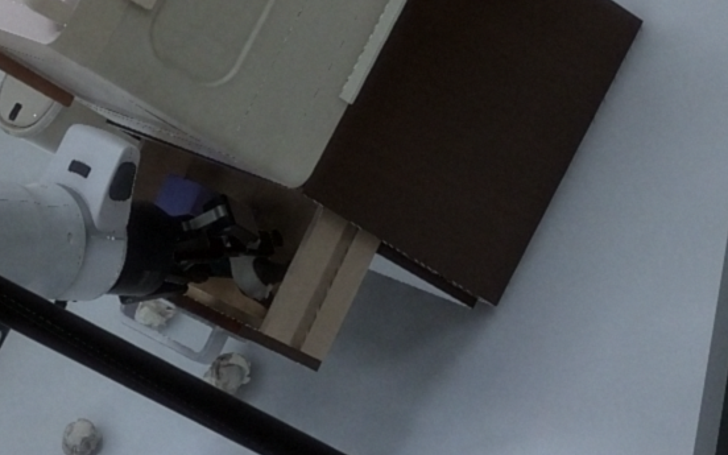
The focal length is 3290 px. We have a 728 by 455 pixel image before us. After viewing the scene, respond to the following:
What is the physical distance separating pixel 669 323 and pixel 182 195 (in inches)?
18.15

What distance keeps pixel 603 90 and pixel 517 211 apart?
122 mm

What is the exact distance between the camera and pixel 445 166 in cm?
258.7

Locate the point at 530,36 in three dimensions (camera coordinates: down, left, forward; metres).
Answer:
(-0.151, -0.132, 2.605)

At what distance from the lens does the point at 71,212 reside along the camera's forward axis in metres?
2.440

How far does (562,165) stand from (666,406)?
0.292 metres

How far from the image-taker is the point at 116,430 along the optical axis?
2.997 metres

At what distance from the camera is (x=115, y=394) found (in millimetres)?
3027

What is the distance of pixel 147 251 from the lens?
8.196 ft

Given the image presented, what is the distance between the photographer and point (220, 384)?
2.856 metres

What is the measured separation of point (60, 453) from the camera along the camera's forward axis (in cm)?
305.6

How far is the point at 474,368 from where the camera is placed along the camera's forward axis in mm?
2625

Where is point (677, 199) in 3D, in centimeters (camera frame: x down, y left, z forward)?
(-2.1, -24.0, 252.4)

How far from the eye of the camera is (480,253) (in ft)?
8.595

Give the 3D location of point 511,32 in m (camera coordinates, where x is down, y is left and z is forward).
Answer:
(-0.154, -0.116, 2.595)
